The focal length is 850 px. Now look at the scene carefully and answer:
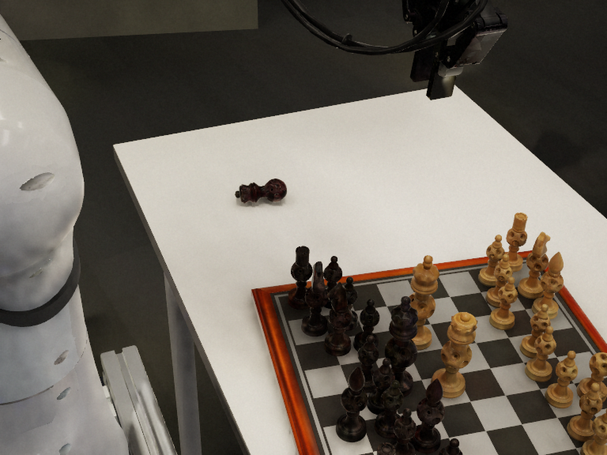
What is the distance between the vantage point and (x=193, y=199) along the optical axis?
1181mm

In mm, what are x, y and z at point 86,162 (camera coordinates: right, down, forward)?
(-657, -198, 2587)

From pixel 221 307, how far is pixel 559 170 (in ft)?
6.10

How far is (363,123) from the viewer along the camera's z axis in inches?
53.50

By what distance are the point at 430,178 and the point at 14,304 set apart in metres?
0.82

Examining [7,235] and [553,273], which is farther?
[553,273]

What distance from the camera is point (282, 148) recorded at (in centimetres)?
129.2

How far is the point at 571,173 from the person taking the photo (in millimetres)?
2607

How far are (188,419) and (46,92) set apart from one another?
122.6 centimetres

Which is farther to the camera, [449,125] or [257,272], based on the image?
[449,125]

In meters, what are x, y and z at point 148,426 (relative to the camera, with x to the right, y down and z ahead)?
(-0.135, 0.174, 0.744)

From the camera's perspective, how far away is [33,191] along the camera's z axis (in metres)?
0.41

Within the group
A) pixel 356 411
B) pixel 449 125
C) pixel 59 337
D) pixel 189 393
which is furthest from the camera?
pixel 189 393

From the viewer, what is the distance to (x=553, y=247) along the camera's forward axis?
1.11 metres

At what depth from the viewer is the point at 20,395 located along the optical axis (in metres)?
0.57

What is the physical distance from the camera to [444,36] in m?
0.57

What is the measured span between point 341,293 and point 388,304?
0.411 feet
